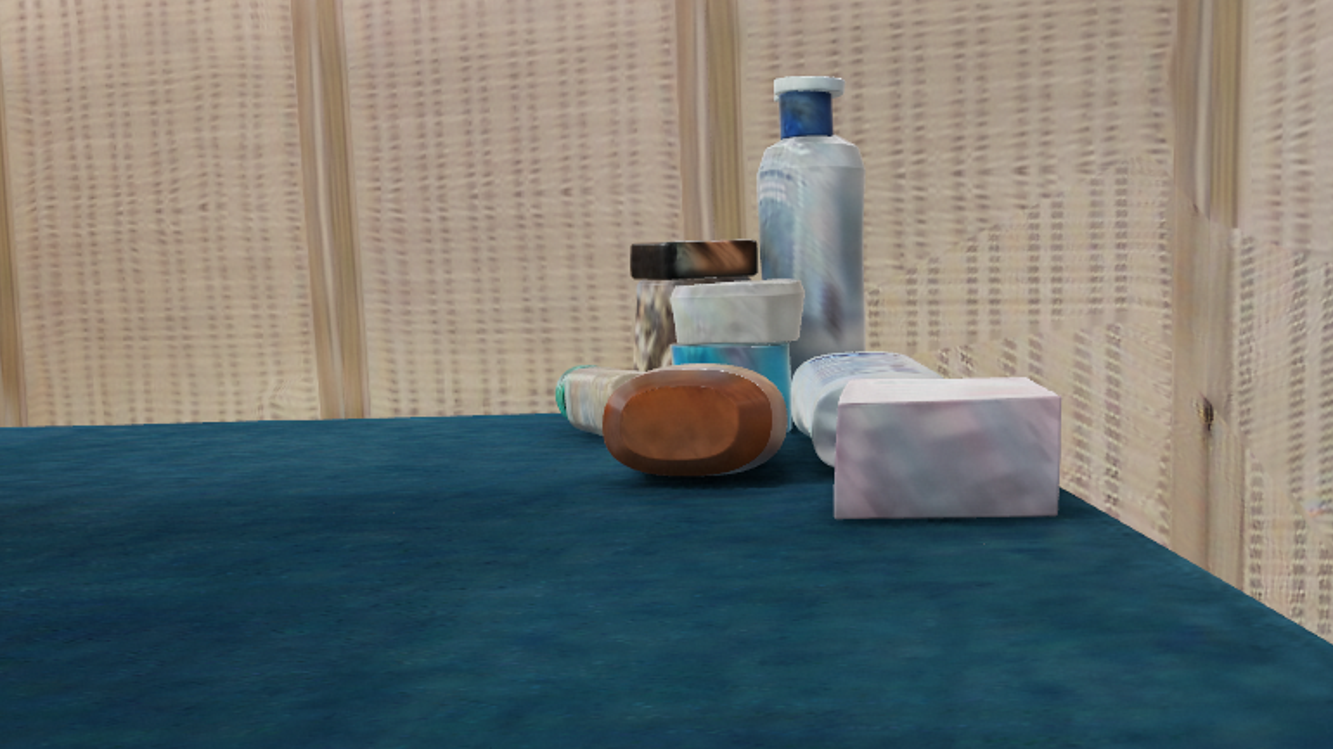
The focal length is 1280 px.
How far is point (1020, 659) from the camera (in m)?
0.251
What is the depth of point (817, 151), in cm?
71.4
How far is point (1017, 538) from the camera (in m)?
0.374
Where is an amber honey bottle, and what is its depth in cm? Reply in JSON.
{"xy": [698, 421], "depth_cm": 48.6}
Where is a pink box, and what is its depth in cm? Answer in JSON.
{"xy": [897, 436], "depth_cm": 40.6}
